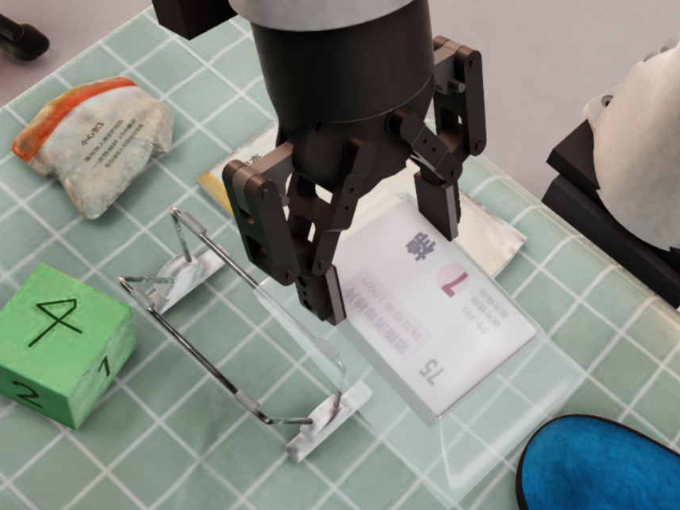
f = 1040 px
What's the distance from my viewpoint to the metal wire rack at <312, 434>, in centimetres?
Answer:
67.0 cm
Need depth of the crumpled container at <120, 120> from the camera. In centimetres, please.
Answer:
77.3 cm
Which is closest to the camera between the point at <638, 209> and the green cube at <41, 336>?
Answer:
the green cube at <41, 336>
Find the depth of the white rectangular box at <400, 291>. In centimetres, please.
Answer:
52.3 cm
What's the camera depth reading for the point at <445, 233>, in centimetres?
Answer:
53.8 cm
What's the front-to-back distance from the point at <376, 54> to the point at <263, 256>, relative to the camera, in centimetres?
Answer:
6.4 cm
